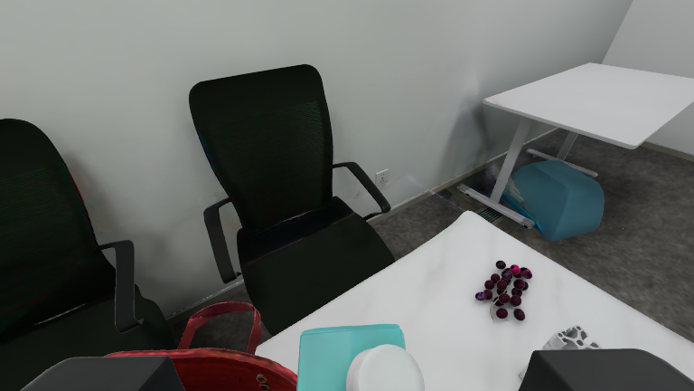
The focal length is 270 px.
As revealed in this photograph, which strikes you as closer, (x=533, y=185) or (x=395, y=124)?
(x=395, y=124)

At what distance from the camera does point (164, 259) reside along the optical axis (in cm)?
107.6

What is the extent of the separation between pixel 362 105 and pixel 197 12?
0.686 m

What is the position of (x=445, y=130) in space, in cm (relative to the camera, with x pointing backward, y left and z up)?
(-167.9, -60.6, 39.6)

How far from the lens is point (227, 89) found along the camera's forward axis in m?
0.847

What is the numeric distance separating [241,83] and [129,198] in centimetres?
52.6

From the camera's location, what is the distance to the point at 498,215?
1768 millimetres

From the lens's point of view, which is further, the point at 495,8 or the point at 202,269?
the point at 495,8

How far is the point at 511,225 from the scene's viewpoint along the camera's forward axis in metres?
1.698

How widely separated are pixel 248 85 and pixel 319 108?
0.252 meters

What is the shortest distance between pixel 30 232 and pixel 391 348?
1.005 metres

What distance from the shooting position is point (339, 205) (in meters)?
1.222

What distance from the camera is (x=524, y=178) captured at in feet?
5.642

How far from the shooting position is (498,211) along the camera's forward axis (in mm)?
1803

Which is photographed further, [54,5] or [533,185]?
[533,185]

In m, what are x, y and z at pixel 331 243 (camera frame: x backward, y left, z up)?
(-1.038, 0.060, -0.183)

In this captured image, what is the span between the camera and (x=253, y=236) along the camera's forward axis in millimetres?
1082

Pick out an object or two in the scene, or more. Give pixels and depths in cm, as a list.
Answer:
- dark red grapes (502, 283): 51.6 cm
